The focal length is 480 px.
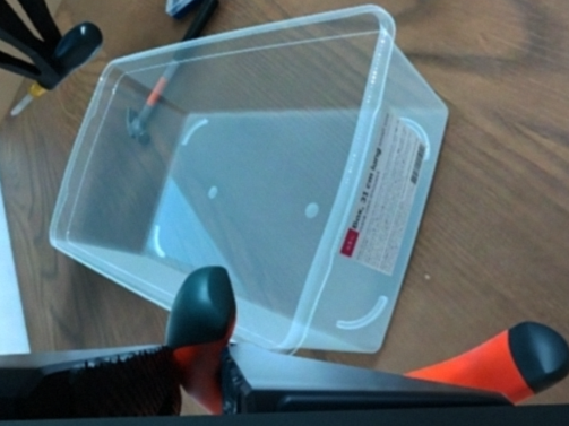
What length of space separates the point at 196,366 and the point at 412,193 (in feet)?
0.713

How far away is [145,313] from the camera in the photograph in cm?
46.8

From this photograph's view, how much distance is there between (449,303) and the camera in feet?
0.939

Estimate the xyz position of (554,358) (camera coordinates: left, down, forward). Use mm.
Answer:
(-53, 29, 103)

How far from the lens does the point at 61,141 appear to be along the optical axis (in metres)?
0.736

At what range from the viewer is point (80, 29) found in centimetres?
30.3

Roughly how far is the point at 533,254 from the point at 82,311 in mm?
475

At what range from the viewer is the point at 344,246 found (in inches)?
9.54

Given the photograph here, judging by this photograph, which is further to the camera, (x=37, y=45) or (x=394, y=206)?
(x=37, y=45)

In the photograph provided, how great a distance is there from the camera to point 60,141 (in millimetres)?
739

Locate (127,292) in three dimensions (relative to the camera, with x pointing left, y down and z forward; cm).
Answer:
(16.9, 8.5, 49.9)

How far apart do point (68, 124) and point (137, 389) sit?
2.505ft

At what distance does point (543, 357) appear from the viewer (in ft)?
0.340

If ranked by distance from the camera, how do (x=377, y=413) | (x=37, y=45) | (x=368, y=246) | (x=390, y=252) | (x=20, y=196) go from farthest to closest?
1. (x=20, y=196)
2. (x=37, y=45)
3. (x=390, y=252)
4. (x=368, y=246)
5. (x=377, y=413)

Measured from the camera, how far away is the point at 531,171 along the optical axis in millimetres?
280

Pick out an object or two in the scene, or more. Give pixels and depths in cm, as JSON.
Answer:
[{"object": "hammer", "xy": [207, 3], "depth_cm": 52.7}, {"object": "clear plastic container", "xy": [207, 124], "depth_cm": 48.0}]

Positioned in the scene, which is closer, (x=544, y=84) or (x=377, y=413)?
(x=377, y=413)

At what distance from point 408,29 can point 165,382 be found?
0.333 metres
